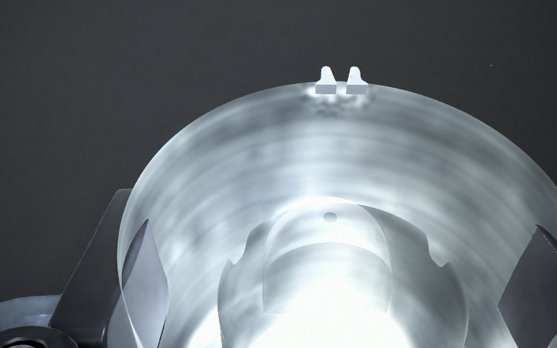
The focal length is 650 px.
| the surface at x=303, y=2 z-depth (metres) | 0.25 |
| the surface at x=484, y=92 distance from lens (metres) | 0.21 |
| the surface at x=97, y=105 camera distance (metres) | 0.21 |
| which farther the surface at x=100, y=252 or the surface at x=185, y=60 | surface at x=185, y=60 |
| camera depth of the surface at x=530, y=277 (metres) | 0.10 |
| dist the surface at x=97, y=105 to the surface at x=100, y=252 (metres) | 0.14 |
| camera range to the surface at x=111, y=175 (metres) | 0.19 |
